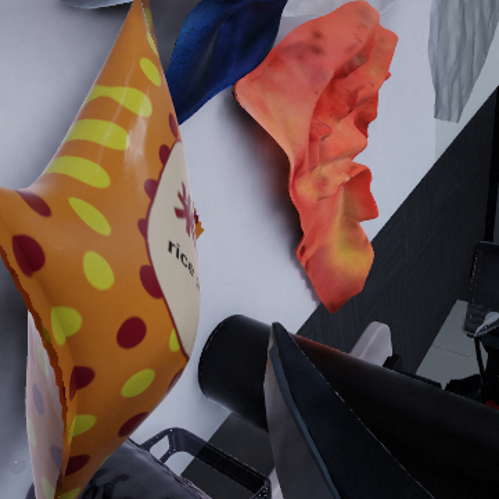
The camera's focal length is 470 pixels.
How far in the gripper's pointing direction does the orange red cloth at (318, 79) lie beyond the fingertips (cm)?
22.6 cm
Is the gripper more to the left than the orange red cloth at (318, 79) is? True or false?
true
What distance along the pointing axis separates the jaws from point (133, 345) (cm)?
1.6 cm
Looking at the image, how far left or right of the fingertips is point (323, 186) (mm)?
117 mm to the right
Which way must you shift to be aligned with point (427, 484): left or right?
right
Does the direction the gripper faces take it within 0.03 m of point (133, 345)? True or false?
true
